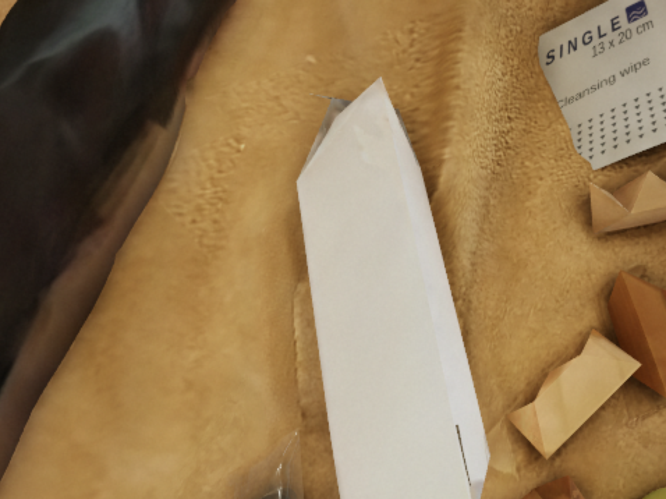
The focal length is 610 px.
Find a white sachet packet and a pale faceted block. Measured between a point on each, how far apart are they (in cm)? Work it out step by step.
White sachet packet: pixel (594, 59), depth ≈ 31.4 cm
Pale faceted block: pixel (537, 420), depth ≈ 28.1 cm
Gap in the image plane ≈ 18.4 cm
Depth gap = 31.4 − 28.1 = 3.3 cm
Total distance = √(gap in the image plane² + depth gap²) = √(18.4² + 3.3²) = 18.7 cm
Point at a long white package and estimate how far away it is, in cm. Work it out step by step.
Position in the image: (364, 285)
Edges: (314, 321), (452, 298)
Size in the image = √((452 − 314)² + (321 − 298)²) = 140 px
True size ≈ 6.3 cm
Distance = focal length × true size ÷ size in the image = 610 × 6.3 ÷ 140 = 27.4 cm
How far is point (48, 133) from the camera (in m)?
0.284
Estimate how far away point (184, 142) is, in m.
0.335
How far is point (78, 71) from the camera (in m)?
0.287
